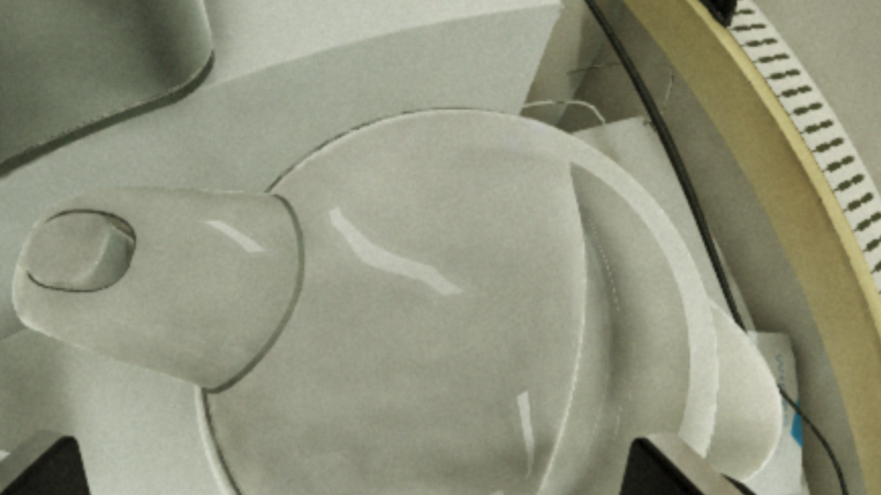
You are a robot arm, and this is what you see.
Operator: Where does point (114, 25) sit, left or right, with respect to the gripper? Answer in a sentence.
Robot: In the photo, point (114, 25) is found to the left of the gripper.
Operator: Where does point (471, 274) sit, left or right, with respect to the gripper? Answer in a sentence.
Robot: In the photo, point (471, 274) is found to the right of the gripper.
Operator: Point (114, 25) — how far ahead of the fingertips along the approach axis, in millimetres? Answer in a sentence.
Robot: In the gripper's forward direction, the gap from the tips to point (114, 25) measures 105mm.
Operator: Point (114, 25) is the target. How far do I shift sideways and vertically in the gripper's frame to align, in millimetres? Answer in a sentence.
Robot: Aligning the claw with point (114, 25) in the gripper's own frame takes 91mm left and 110mm up.
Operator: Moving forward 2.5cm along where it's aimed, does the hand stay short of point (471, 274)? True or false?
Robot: false
